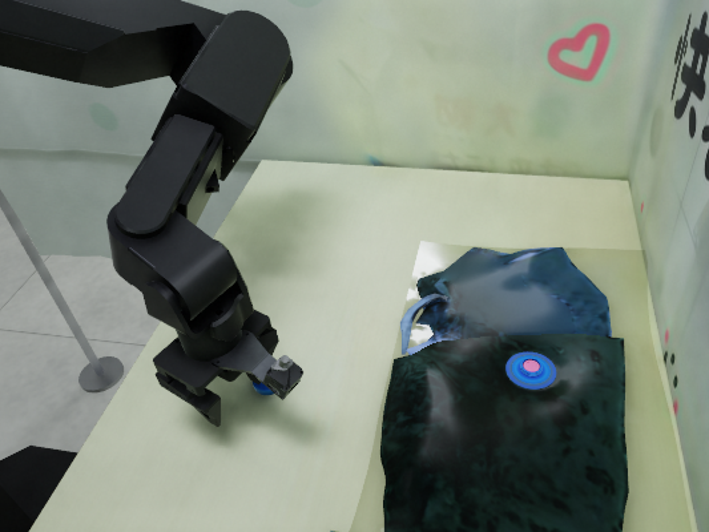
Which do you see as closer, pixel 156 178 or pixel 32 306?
pixel 156 178

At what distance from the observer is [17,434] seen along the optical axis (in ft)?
5.237

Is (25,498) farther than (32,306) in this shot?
No

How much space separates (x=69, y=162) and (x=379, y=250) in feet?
2.364

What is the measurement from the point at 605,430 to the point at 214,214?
2.807 feet

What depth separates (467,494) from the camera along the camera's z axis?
0.533 metres

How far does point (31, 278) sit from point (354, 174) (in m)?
1.549

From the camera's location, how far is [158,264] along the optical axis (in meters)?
0.510

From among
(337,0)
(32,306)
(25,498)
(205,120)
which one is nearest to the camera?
(205,120)

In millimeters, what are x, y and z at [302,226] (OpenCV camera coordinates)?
(-77, -58, 912)

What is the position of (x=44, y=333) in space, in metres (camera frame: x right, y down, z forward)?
(-0.943, 0.204, 1.877)

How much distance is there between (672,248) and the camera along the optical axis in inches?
26.11

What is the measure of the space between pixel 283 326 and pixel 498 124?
0.433 metres

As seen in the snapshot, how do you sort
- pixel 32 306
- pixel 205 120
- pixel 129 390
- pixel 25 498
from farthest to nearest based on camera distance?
1. pixel 32 306
2. pixel 25 498
3. pixel 129 390
4. pixel 205 120

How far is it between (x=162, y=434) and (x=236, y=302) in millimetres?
197

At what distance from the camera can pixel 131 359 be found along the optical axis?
1.757 meters

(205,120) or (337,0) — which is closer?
(205,120)

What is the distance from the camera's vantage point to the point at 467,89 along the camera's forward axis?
0.872 meters

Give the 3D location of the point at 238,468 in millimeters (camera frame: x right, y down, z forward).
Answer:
(-115, 203, 613)

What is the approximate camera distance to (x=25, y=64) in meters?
0.583

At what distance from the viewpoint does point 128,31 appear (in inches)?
23.52

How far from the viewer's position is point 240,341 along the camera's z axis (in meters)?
0.585

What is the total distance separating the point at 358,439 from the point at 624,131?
57.6 cm
